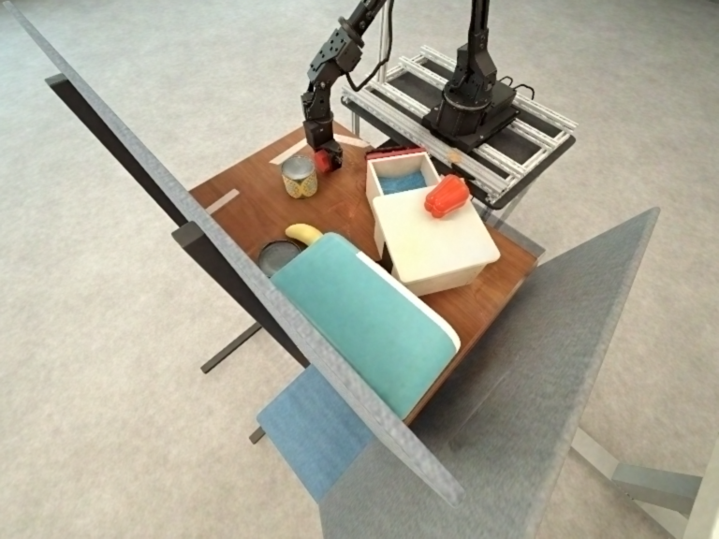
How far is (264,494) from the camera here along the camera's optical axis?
87.7cm

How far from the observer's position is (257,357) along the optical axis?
3.509 feet

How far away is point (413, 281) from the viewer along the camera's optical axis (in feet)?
1.230

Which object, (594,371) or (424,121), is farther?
(424,121)

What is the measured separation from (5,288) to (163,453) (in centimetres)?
103.8

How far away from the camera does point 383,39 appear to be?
0.657 meters

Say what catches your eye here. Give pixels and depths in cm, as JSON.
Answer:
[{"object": "drawer", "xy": [379, 165], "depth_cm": 51.2}, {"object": "yellow toy banana", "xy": [306, 238], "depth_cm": 49.6}]

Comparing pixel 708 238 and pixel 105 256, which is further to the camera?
pixel 708 238

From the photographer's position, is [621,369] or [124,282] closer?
[621,369]

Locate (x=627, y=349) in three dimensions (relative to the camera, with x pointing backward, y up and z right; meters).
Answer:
(-1.103, -0.314, 1.054)

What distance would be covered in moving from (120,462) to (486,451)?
117.5cm

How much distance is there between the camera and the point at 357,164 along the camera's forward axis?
0.619 metres

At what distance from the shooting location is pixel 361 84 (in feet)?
1.487

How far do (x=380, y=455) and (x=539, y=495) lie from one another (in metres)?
0.287

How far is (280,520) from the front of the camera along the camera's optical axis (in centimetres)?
84.8

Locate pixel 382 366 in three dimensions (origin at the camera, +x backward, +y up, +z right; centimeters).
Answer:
(-27.4, -9.5, 2.2)

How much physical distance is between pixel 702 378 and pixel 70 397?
231.8 cm

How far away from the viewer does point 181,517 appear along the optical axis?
848 millimetres
